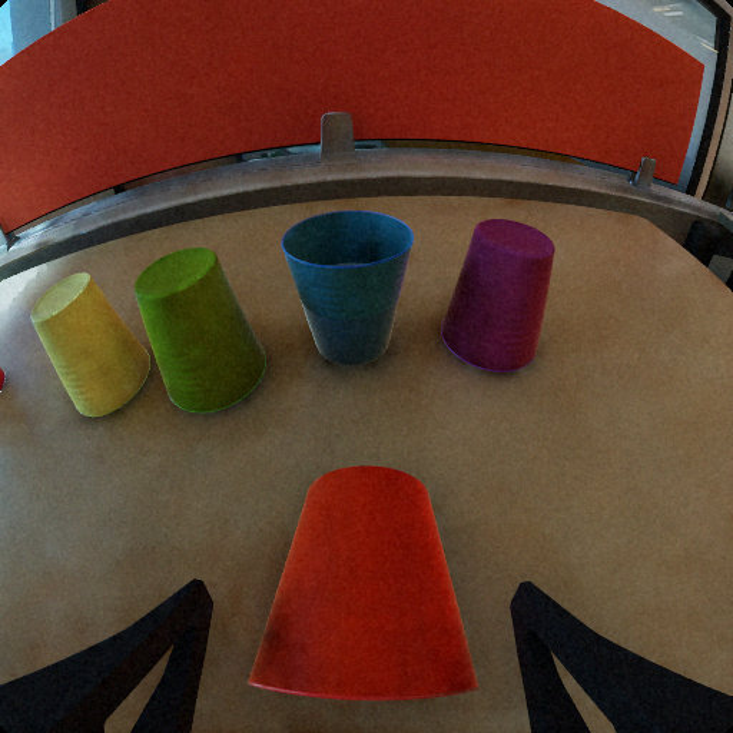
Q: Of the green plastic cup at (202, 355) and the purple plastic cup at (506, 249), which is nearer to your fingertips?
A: green plastic cup
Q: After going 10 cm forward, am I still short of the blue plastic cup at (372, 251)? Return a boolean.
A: true
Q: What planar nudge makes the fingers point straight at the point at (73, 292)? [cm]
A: left: 18.6, up: 8.8
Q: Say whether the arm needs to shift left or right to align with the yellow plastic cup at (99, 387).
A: left
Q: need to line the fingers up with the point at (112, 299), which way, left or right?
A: left
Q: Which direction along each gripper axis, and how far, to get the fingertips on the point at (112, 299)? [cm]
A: left: 27.2, up: 6.7, forward: 25.3
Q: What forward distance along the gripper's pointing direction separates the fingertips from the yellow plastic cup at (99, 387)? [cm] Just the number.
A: 11.7
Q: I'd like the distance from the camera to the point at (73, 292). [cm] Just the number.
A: 16.9
